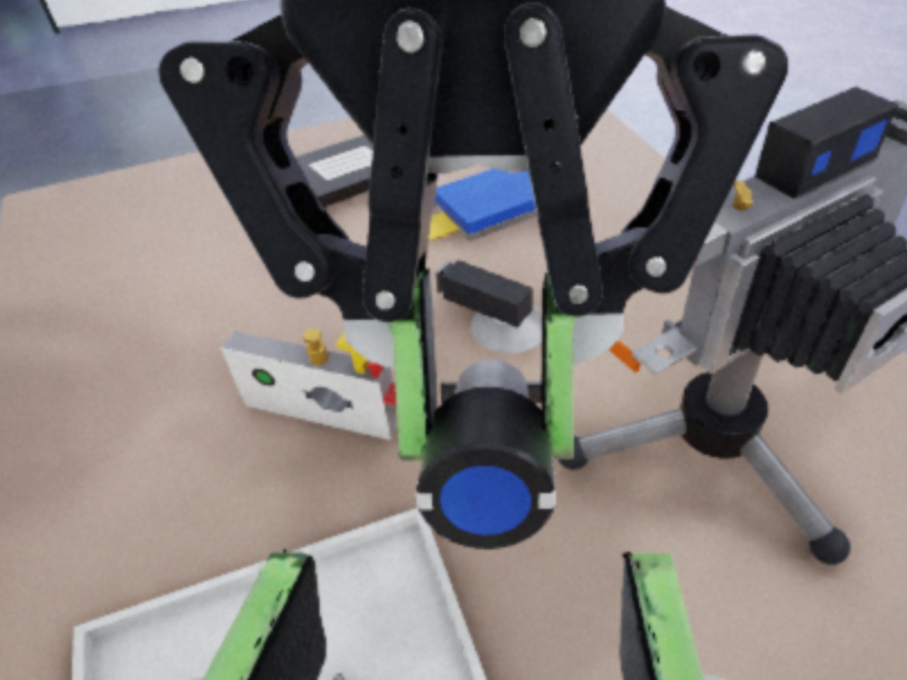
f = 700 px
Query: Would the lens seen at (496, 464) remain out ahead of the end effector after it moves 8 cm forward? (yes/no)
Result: No.
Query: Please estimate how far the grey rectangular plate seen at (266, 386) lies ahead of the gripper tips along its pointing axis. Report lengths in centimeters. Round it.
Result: 29 cm more.
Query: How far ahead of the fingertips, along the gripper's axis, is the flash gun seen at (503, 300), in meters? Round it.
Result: About 0.36 m, forward only.
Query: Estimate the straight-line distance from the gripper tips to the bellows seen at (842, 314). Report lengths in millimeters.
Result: Roughly 208 mm.
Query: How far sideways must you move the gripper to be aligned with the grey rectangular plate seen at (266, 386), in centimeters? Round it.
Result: I'd say 15 cm to the left.
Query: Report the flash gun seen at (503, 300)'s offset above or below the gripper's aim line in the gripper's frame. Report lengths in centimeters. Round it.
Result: It's 4 cm down.
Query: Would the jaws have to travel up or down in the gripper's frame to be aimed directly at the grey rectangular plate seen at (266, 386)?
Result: Move down.
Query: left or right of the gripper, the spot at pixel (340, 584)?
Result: Pretty sure it's left.
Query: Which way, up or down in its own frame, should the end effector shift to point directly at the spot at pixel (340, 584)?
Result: It's down.
